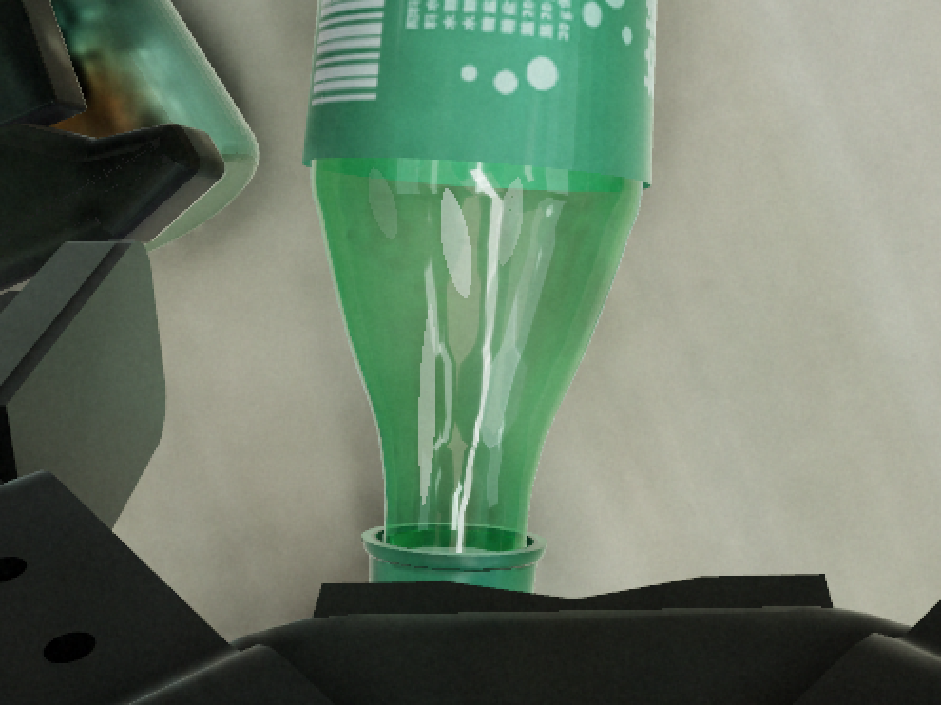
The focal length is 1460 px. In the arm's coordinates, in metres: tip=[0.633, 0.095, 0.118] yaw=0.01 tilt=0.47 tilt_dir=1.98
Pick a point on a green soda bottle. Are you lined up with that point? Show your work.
Green soda bottle: at (527, 168)
Spot straight below the gripper: (712, 303)
Gap right in the image ≈ -0.023 m
Gap up in the image ≈ 0.022 m
Image right, in the arm's axes = (cos(yaw), sin(yaw)) = (cos(0.01), sin(0.01)) = (1.000, 0.010)
Image up, in the arm's axes = (-sin(yaw), cos(yaw)) = (-0.010, 1.000)
Move = gap right · image right + gap up · image up = -0.023 · (1.000, 0.010) + 0.022 · (-0.010, 1.000) = (-0.023, 0.022) m
Goal = tip + move = (0.633, 0.095) + (-0.023, 0.022) = (0.610, 0.117) m
Length of the move = √((-0.023)² + 0.022²) = 0.032 m
Lined up (within 0.02 m)? 0.032 ≥ 0.02, so no
